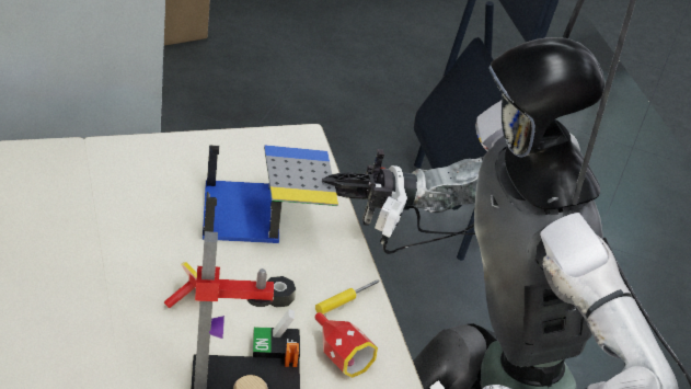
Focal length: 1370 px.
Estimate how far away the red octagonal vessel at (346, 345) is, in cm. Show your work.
Physical size ≈ 10.8 cm
Endpoints: (315, 314), (368, 368)
Size in the image = √((368 − 315)² + (368 − 314)²) = 76 px
Depth = focal length × physical size ÷ size in the image = 1370 × 10.8 ÷ 76 = 194.7 cm
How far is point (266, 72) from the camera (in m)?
3.902
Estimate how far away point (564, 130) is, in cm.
176.8
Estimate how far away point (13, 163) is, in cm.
215.1
